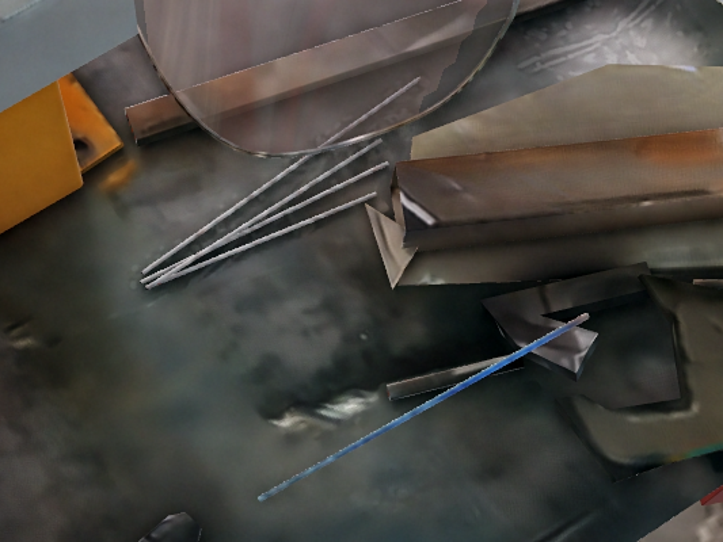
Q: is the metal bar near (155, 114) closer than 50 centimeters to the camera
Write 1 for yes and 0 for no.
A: 0
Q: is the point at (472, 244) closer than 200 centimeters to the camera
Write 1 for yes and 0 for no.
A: 1
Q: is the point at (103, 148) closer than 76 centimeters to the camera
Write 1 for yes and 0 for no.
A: 0
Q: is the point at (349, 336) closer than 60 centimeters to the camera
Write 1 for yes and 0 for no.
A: 0
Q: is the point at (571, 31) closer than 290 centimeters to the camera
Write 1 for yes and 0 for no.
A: 1
